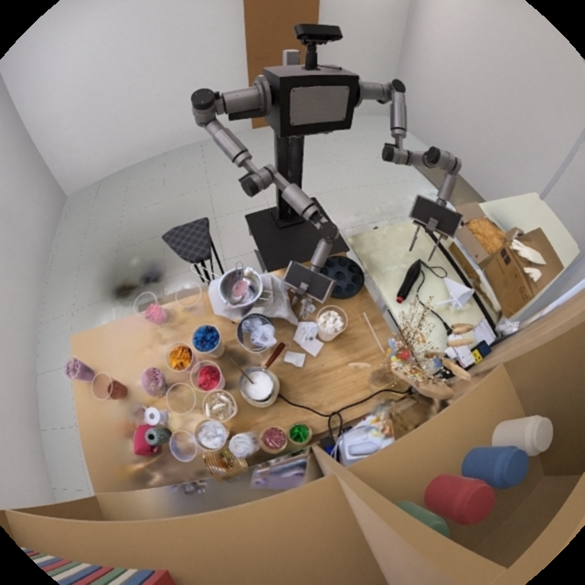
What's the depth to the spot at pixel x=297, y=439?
around 64.8 cm
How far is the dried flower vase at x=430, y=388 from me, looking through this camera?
around 45.6 cm
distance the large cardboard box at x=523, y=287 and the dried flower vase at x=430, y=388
around 47.2 cm
